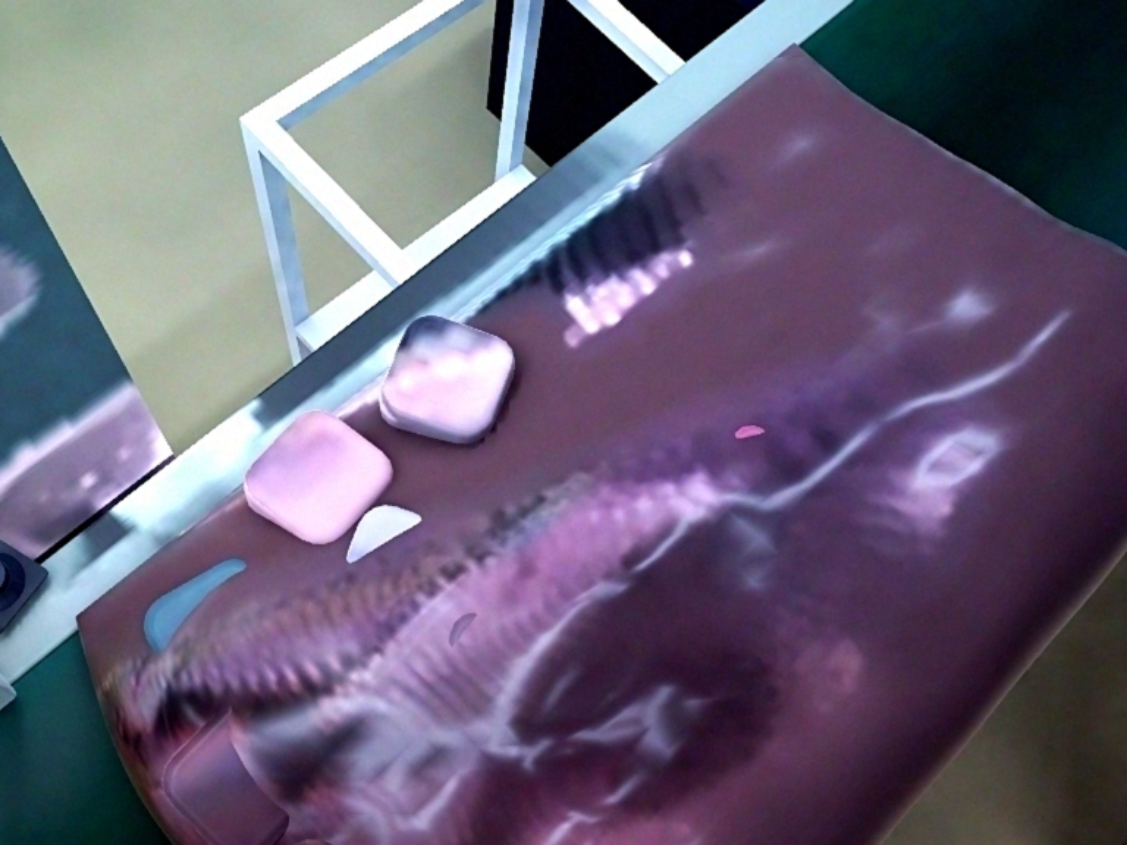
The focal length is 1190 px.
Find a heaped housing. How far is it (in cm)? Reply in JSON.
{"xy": [192, 772], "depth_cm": 70.9}
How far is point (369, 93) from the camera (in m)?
1.89
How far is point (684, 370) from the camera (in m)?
0.84
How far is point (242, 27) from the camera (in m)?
1.91
